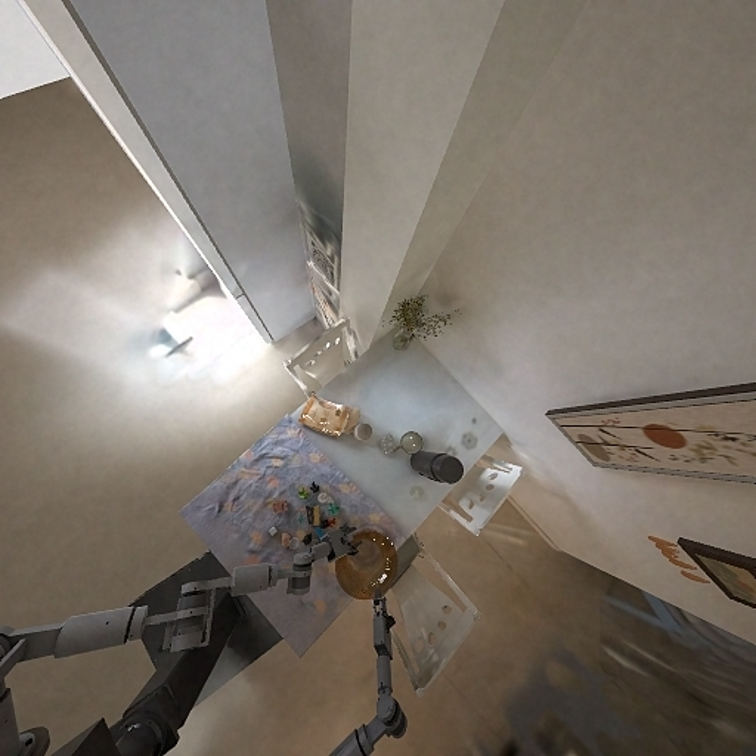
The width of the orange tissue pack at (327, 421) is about 0.7 ft.
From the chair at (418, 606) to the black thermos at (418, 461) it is 2.4 ft.
